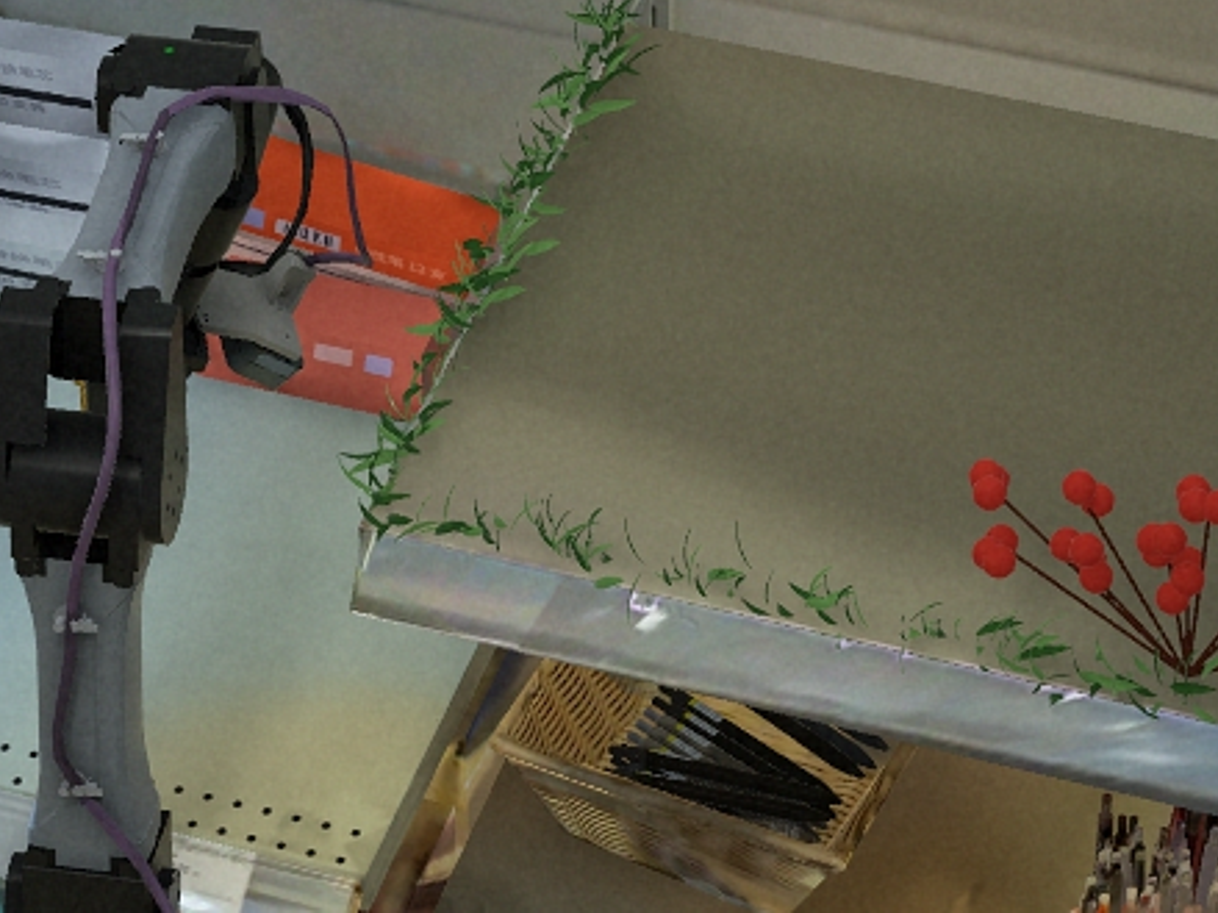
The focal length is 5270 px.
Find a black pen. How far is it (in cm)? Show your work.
Pixel: (739, 775)
Edge pixels: (607, 749), (842, 801)
Size in the image = sqrt((842 - 607)^2 + (801 - 749)^2) = 241 px
Physical size: about 14.5 cm
Depth = focal length * physical size / size in the image = 5270 * 14.5 / 241 = 317.1 cm
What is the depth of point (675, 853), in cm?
306.9
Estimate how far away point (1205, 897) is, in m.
2.95
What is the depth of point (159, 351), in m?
2.59
